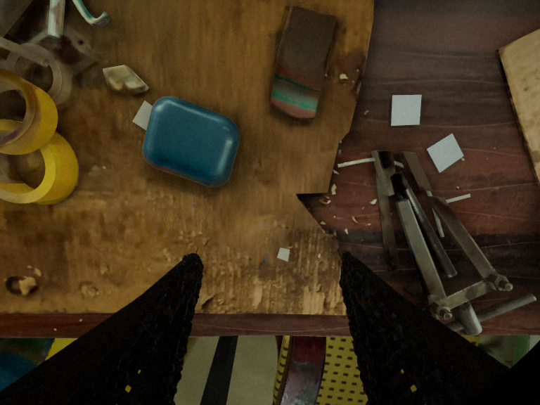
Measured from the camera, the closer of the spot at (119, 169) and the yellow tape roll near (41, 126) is the yellow tape roll near (41, 126).
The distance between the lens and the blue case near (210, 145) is 0.122 meters.
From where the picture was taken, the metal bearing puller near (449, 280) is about 0.149 meters away.
